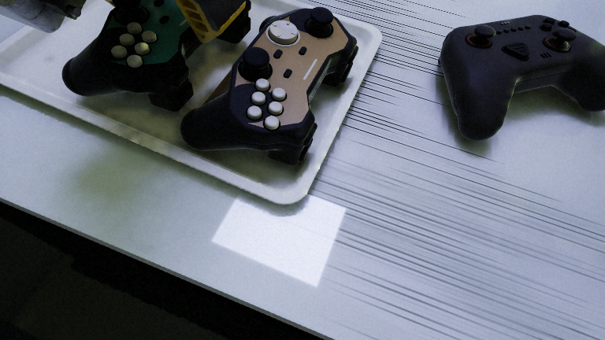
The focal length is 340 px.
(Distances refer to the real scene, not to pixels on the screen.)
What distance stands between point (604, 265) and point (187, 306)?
0.619 meters

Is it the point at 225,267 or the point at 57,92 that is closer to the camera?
the point at 225,267

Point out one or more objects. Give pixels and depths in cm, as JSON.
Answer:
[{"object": "copper black game controller", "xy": [267, 118], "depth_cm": 21.0}, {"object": "dark grey controller", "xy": [531, 56], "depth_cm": 26.4}]

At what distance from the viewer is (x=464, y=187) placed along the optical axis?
0.252 metres

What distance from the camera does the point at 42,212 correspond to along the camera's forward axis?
221 mm

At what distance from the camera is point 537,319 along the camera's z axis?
0.207 m

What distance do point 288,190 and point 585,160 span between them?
246 mm

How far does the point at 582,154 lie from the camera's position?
0.276m

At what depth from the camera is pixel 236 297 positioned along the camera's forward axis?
0.202 m

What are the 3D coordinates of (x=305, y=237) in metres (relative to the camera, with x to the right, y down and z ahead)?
(0.002, 0.045, 0.224)

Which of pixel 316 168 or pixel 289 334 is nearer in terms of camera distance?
pixel 316 168

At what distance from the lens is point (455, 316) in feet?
0.670

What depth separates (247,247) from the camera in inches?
8.57

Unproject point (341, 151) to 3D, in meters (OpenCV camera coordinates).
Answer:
(0.030, -0.014, 0.262)

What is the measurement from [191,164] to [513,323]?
0.230m

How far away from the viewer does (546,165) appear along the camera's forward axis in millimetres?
268

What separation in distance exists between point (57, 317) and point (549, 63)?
81.0 centimetres

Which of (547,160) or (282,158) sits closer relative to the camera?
(282,158)
